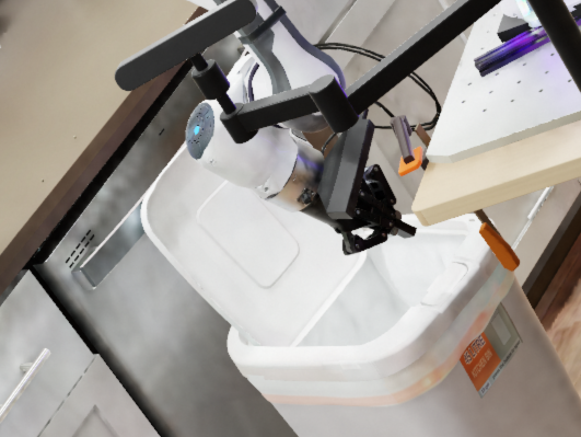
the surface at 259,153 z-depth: 313 cm.
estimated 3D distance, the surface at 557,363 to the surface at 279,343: 39 cm.
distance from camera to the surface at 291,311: 355 cm.
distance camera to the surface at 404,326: 330 cm.
